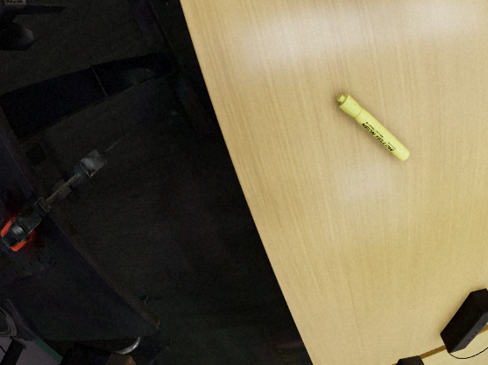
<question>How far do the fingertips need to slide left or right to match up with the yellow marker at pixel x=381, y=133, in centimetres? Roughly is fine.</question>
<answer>right 13 centimetres</answer>
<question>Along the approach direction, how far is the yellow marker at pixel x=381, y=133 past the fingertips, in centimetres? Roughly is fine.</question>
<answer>about 25 centimetres</answer>
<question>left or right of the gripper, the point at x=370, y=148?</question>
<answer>right</answer>
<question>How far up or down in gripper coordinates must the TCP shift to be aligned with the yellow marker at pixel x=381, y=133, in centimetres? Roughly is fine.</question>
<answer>up 5 centimetres</answer>
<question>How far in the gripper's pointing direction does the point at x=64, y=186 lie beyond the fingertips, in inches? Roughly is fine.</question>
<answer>about 5 inches</answer>
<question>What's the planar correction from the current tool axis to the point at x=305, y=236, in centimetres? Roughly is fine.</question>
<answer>right 5 centimetres, then down 10 centimetres</answer>
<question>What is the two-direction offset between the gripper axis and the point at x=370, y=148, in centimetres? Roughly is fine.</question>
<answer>right 12 centimetres, then up 3 centimetres</answer>
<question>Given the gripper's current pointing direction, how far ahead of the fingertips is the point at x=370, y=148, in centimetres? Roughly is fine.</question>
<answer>about 27 centimetres</answer>
